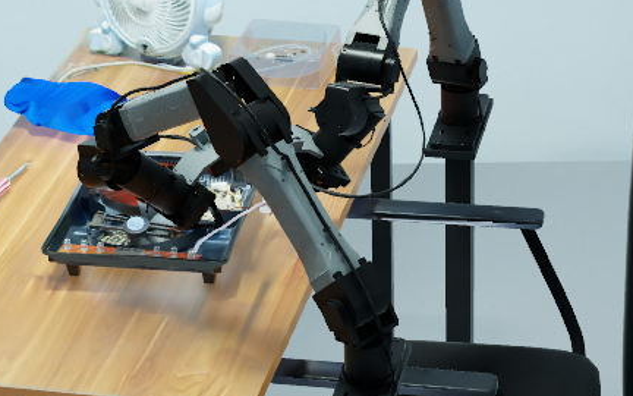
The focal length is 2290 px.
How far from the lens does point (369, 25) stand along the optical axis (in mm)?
3299

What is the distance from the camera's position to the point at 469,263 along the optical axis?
3.804 m

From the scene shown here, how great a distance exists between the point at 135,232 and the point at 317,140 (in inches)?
11.69

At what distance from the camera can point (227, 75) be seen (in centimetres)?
302.8

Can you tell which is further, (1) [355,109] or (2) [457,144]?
(2) [457,144]

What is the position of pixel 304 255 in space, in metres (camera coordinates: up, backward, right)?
(-0.075, -2.976, -0.016)

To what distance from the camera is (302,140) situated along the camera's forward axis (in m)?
3.249

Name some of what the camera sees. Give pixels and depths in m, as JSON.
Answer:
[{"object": "blue cloth", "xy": [40, 99], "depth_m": 3.768}]

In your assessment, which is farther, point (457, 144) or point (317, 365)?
point (457, 144)

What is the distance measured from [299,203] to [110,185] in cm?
37.3

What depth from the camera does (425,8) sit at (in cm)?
352.2

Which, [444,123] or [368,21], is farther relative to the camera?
[444,123]

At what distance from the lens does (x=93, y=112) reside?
370.9 cm

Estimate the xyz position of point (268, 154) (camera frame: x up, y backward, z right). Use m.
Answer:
(0.056, -2.963, -0.062)

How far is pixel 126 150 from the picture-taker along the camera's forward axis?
3162mm

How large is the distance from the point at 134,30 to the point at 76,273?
2.501 ft

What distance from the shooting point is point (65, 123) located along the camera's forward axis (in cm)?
371.9

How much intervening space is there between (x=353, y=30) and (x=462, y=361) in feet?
2.000
